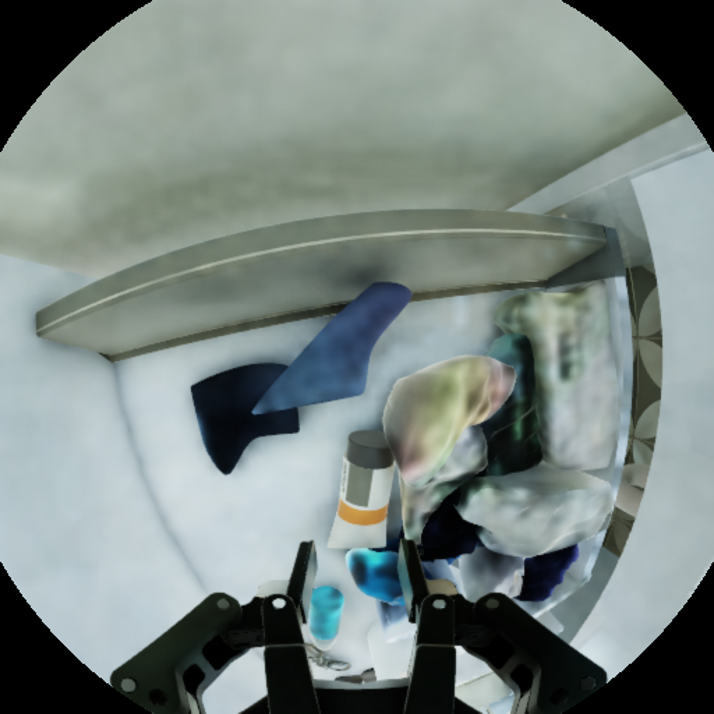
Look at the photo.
[request] How far away from the viewer does the point at x=615, y=381 sit?
A) 12.7 cm B) 6.0 cm C) 26.8 cm
[reply] A) 12.7 cm
[request] How far away from the viewer does the crumpled packet at x=520, y=501 sit?
A) 8.5 cm B) 12.3 cm
[reply] B) 12.3 cm
[request] How far away from the viewer does the point at x=151, y=431 sit?
A) 15.0 cm B) 28.0 cm
[reply] A) 15.0 cm
[request] How far away from the viewer does the point at x=484, y=589 sit?
A) 13.5 cm B) 7.5 cm
[reply] A) 13.5 cm
[request] Left of the end effector or right of it, where's the point at x=151, y=431?
A) left B) right
[reply] A) left
[request] Teleop check: in the wrist view, should I jog up or down to line up with the crumpled packet at x=520, y=501, and how far?
[reply] Up by 1.7 cm
[request] Tell me the horizontal and vertical moves to align the end effector with the point at x=615, y=381.
A) right by 16.4 cm, then up by 8.0 cm B) right by 16.4 cm, then down by 8.0 cm C) left by 16.4 cm, then up by 8.0 cm D) left by 16.4 cm, then down by 8.0 cm
[reply] A) right by 16.4 cm, then up by 8.0 cm
